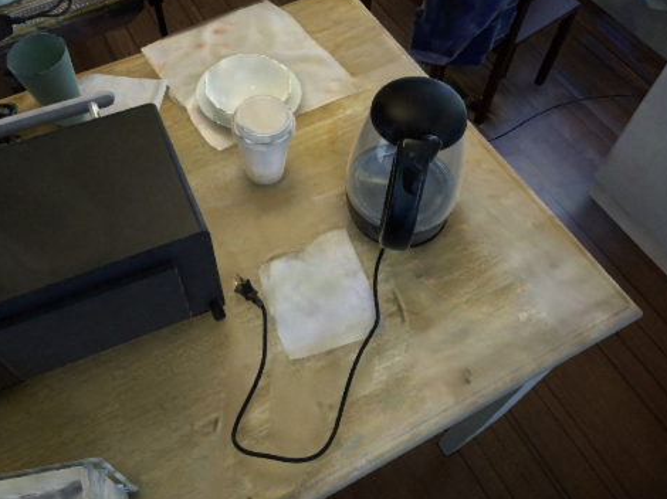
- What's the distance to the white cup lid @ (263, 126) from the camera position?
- 809 millimetres
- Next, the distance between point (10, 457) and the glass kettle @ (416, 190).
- 562 millimetres
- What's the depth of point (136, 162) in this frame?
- 662 millimetres
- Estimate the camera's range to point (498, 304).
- 831 millimetres
